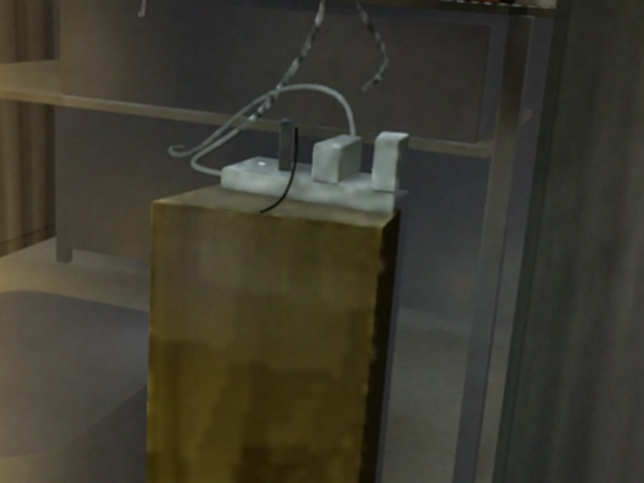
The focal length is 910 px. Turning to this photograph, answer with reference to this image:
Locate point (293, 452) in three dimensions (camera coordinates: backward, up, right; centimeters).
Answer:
(-102.3, -23.7, -3.2)

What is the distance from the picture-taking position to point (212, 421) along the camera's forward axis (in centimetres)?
103.2

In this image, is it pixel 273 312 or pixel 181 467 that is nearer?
pixel 273 312

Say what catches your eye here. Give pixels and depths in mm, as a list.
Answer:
- white electrical accessory [339, 161]: 996 mm
- cord [289, 72]: 1099 mm

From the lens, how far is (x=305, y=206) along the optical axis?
1.004 meters

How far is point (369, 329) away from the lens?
969 mm

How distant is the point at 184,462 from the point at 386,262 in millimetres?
334

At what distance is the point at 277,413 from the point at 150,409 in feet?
0.492

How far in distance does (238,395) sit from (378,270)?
0.219 meters

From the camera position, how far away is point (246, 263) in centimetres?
97.6

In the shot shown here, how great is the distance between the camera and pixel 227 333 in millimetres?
1001

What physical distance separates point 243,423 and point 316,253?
0.724 feet

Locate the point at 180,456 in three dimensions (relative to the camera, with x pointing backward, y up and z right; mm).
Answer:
(-1051, -249, -164)

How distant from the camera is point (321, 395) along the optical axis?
99.9 cm

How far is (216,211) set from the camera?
3.174 feet

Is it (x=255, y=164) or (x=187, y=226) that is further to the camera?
(x=255, y=164)

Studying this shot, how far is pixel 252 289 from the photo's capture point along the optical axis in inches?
38.67
